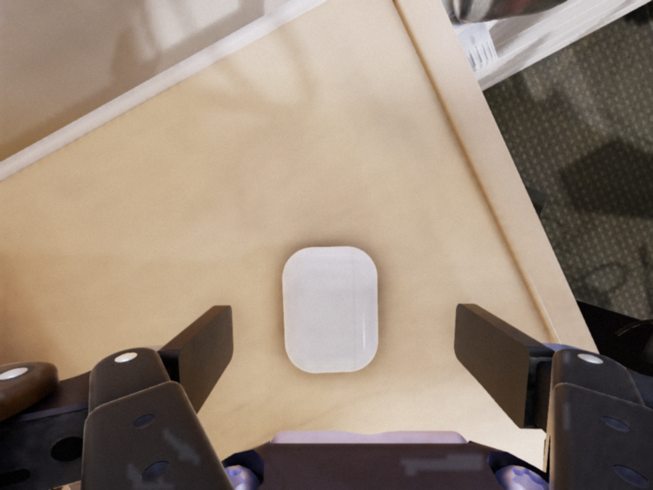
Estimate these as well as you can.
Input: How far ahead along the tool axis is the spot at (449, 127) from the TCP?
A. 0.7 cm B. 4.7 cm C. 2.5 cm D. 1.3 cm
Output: C. 2.5 cm
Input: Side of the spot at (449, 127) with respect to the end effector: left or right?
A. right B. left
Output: A. right
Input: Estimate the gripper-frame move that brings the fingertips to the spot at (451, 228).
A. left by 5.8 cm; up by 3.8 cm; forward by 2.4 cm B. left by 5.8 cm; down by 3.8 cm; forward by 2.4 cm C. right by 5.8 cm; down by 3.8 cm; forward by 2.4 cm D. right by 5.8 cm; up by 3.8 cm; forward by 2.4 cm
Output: D. right by 5.8 cm; up by 3.8 cm; forward by 2.4 cm
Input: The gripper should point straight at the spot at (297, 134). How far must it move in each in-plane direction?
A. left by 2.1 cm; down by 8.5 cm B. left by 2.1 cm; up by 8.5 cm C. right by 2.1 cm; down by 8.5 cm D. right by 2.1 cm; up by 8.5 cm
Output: B. left by 2.1 cm; up by 8.5 cm
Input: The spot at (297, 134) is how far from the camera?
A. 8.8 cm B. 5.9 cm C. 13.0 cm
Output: C. 13.0 cm
